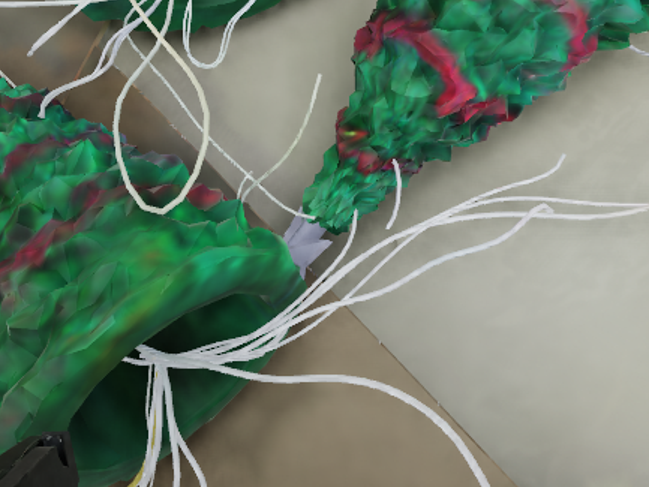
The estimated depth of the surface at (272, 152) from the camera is 272 millimetres.
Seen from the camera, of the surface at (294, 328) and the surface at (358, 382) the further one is the surface at (294, 328).
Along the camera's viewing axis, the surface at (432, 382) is 259 millimetres out.
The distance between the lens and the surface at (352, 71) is 269 millimetres.
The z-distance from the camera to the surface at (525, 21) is 200 millimetres.
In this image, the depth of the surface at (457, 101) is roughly 213 millimetres.
